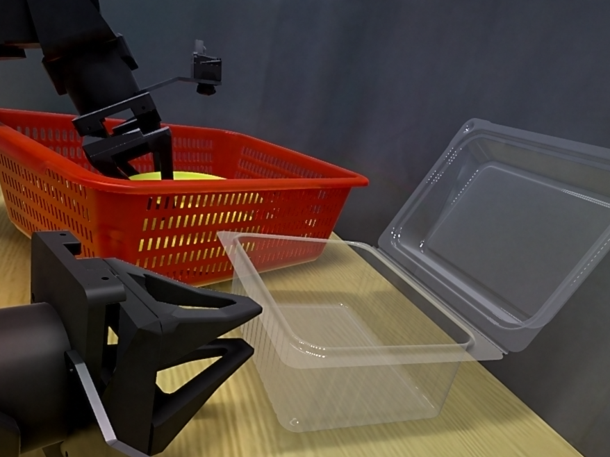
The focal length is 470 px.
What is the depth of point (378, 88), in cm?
65.6
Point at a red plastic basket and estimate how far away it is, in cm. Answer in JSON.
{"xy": [110, 239], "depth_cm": 34.4}
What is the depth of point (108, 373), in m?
0.223
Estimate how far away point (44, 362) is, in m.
0.168
